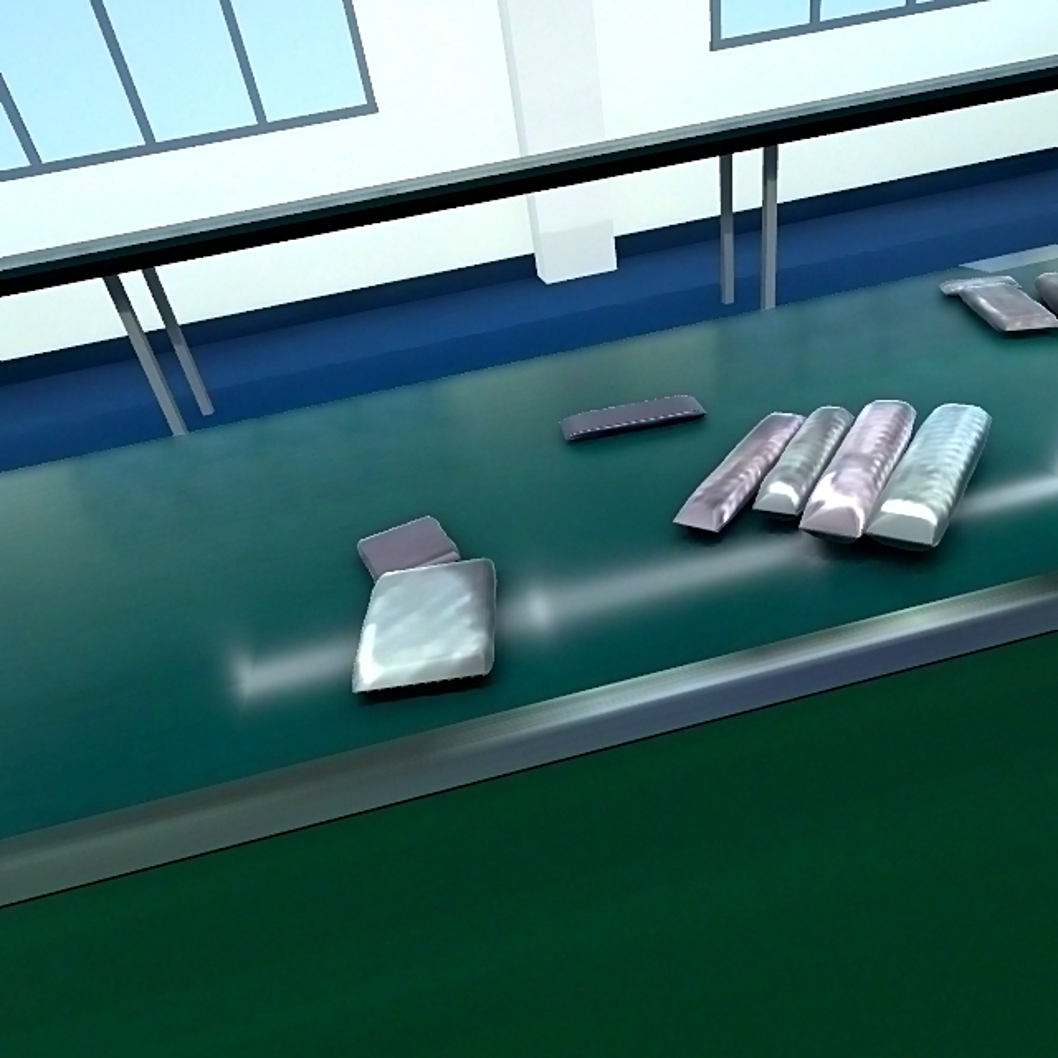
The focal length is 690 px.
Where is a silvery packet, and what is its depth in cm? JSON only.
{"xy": [405, 629], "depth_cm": 22.1}
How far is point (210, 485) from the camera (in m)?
0.375
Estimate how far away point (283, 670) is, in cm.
22.9
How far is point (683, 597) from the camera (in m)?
0.228
